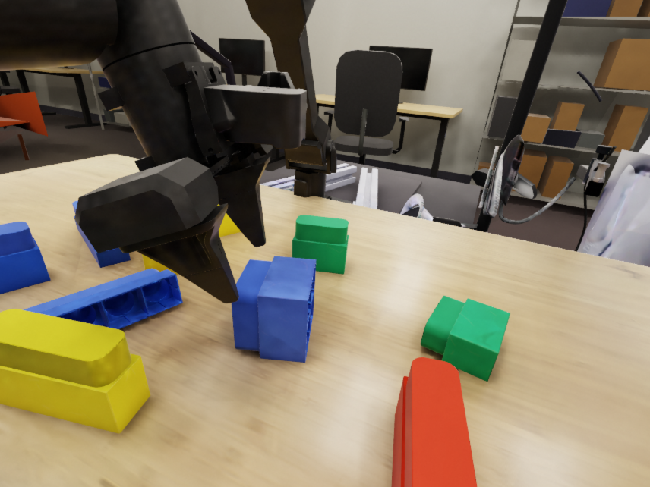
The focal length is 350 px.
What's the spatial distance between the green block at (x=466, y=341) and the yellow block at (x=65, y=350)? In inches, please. ~10.7 in
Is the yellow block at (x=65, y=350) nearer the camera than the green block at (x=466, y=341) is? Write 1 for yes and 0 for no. 1
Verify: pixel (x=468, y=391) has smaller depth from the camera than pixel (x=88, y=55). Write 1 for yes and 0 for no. 0
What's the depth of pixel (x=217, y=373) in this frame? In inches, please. 10.6 in from the camera.
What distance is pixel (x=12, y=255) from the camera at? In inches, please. 13.3 in or so.
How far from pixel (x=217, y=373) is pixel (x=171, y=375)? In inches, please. I'd say 1.3 in.
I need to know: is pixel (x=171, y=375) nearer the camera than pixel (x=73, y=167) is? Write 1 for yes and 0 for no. 1
